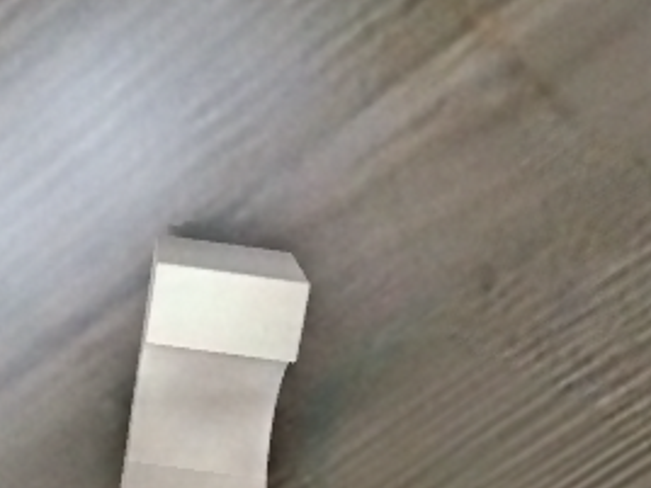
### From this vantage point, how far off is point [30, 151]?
20.5 cm.

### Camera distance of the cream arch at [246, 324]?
18.8 cm.

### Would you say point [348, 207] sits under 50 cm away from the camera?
Yes.

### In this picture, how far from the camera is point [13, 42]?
20.1 cm.

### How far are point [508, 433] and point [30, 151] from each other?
11.9 cm.

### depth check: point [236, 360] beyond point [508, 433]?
No.

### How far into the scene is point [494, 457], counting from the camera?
23.2 cm.

